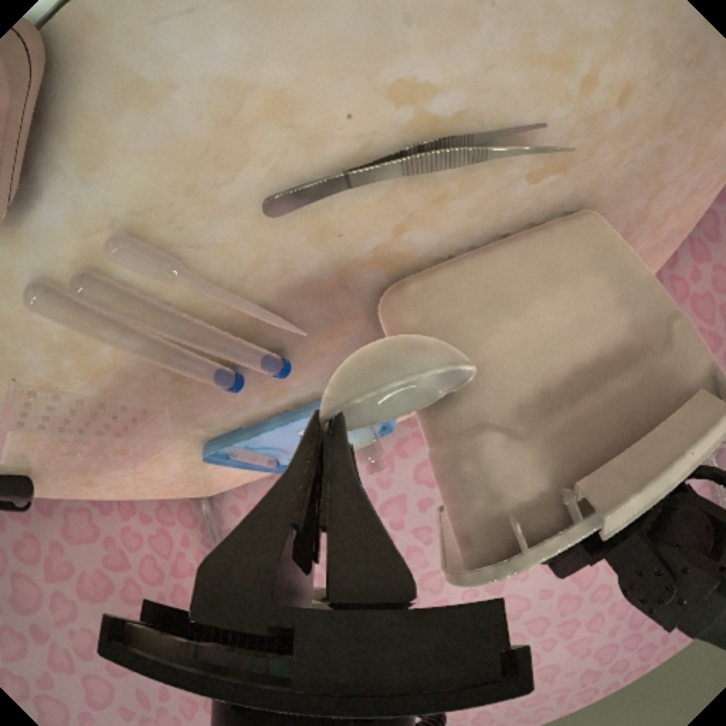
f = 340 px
What distance is there between the metal tweezers at column 416, row 160 and the white porcelain dish at column 437, row 369, in inches? A rough figure will do.

Somewhere around 3 in.

From the camera, how far is the plastic dropper at column 143, row 258, in inches? A rough figure will do.

I'd say 4 in.

Which one's further back, the white storage box at column 562, row 438 or the test tube at column 91, row 282?

The white storage box is the farther one.

